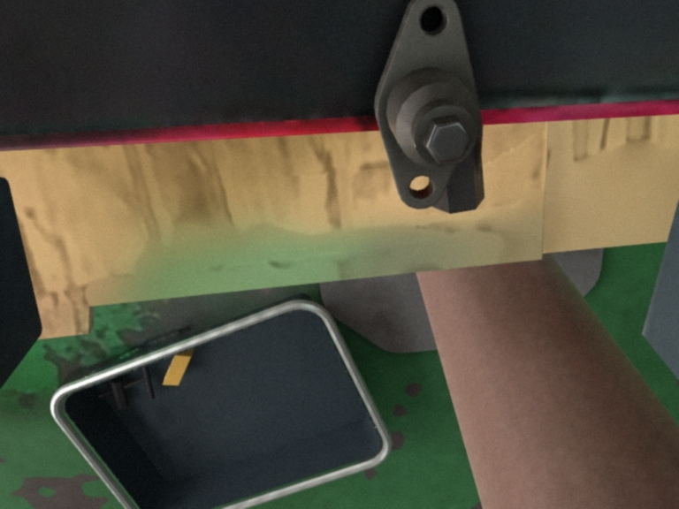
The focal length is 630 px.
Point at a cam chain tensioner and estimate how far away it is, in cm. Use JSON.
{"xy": [426, 95], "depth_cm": 11.2}
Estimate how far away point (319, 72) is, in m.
0.130
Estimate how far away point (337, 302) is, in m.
1.073
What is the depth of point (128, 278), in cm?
31.6
